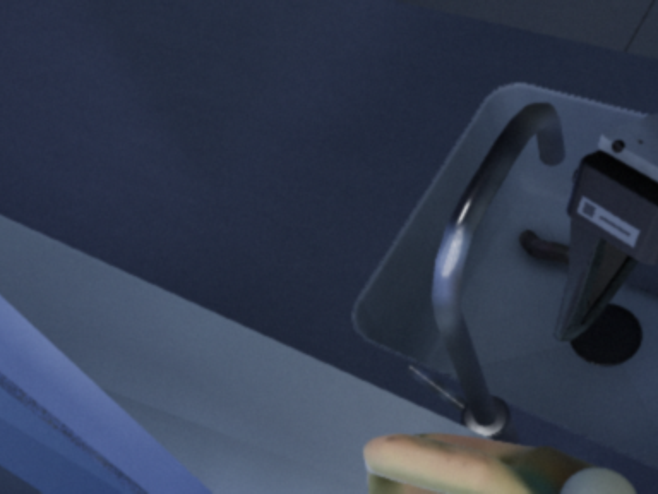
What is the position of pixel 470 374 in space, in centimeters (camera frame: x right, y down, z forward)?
(11.1, 10.0, 76.8)

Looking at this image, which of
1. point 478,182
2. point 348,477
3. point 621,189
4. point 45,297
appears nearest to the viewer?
point 621,189

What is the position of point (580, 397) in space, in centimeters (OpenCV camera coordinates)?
(27.6, 16.5, 108.1)

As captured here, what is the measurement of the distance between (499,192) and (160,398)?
57.0 cm

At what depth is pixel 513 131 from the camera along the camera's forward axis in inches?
27.53

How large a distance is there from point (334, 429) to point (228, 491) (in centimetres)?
9.5

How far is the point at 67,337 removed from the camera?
2.912ft

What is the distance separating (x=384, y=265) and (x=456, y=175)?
0.151 metres

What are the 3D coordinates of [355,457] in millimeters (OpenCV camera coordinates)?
(20, 159, 746)

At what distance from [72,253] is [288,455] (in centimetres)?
32.0

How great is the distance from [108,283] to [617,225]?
642 millimetres

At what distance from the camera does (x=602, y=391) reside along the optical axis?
1.077 meters

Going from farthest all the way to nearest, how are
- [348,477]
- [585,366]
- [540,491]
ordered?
[585,366] → [348,477] → [540,491]

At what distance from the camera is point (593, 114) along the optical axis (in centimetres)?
109.6

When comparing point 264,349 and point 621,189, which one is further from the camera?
point 264,349

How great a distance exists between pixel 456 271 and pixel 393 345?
1.488 ft

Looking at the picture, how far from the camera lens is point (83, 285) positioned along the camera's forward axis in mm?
916

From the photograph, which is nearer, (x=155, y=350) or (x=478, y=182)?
(x=478, y=182)

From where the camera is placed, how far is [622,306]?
112.8 cm

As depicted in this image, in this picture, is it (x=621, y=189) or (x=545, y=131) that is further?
(x=545, y=131)

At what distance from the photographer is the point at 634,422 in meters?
1.048

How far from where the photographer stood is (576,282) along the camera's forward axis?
0.435 metres

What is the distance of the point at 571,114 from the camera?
1118 mm
